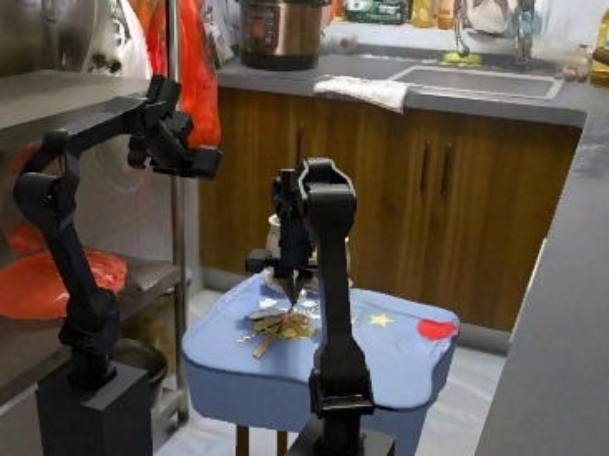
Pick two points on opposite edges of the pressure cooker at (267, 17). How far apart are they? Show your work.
True size ≈ 27.2 cm
Edge pixels: (238, 17), (321, 17)
Size in pixels = 321 − 238 = 83 px
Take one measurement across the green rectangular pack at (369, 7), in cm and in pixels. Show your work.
True size ≈ 22.8 cm
Edge pixels: (347, 7), (407, 7)
Size in pixels = 407 − 347 = 60 px
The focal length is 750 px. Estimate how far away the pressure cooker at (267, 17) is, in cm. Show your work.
Depth = focal length × true size ÷ size in pixels = 750 × 27.2 ÷ 83 = 245.8 cm
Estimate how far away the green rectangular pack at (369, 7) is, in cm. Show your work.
Depth = focal length × true size ÷ size in pixels = 750 × 22.8 ÷ 60 = 285.0 cm
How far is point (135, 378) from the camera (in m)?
1.332
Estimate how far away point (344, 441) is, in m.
1.104
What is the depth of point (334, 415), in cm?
109.7
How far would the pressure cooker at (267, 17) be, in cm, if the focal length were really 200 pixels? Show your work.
Depth = focal length × true size ÷ size in pixels = 200 × 27.2 ÷ 83 = 65.5 cm
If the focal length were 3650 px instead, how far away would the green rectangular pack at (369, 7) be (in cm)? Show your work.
Depth = focal length × true size ÷ size in pixels = 3650 × 22.8 ÷ 60 = 1387.0 cm
